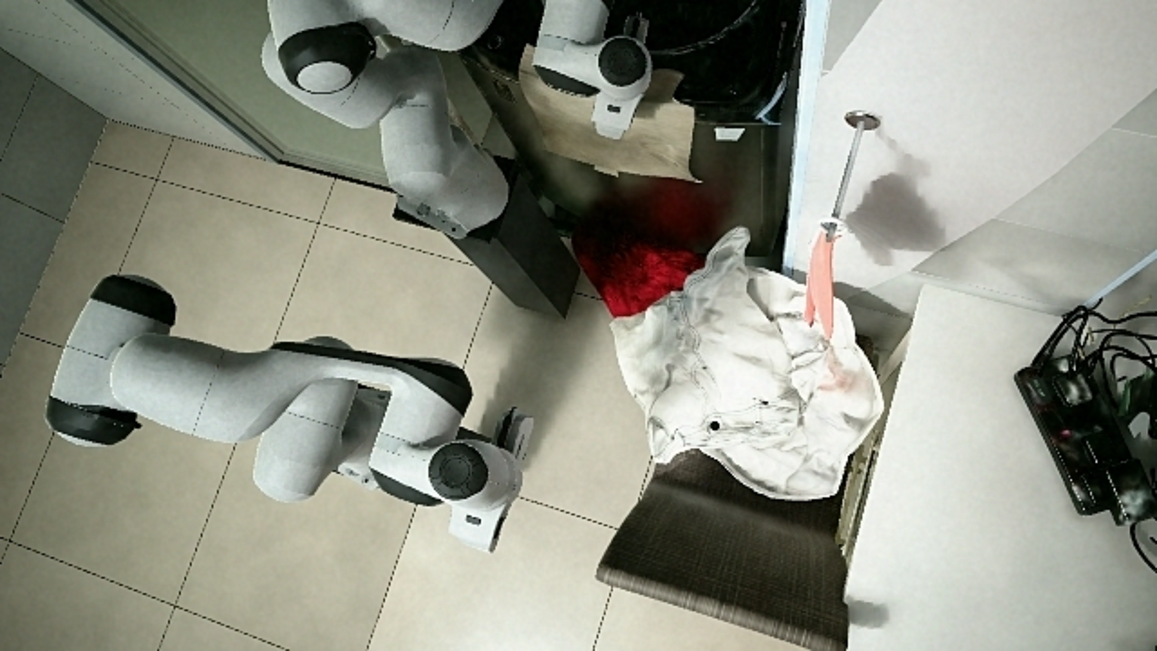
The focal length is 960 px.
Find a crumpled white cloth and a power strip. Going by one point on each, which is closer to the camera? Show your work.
Crumpled white cloth: pixel (678, 357), depth: about 169.8 cm
Power strip: pixel (1076, 438), depth: about 144.4 cm
Comparison: 144.4 < 169.8
Closer: power strip
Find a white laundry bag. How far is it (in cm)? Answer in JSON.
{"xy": [875, 415], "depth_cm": 164.7}
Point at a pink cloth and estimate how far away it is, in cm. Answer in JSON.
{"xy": [823, 292], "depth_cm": 117.0}
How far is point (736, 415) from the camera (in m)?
1.698
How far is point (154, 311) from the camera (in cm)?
119.2
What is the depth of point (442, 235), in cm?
264.3
